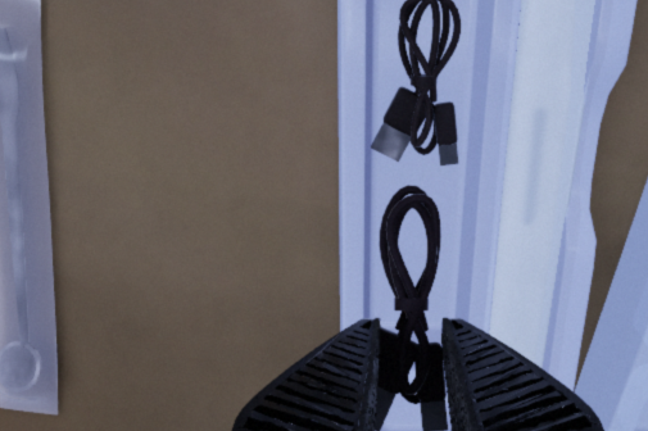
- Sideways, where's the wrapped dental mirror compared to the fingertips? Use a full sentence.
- The left/right gap between the gripper fingers and the wrapped dental mirror measures 15.4 cm to the left.
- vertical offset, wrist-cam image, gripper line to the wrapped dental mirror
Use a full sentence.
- To line the gripper up with the wrapped dental mirror in its own frame, it must move 1.5 cm up.
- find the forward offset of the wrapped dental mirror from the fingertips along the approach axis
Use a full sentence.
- Only counting the approach direction, the wrapped dental mirror is forward of the fingertip plane by 7.3 cm.
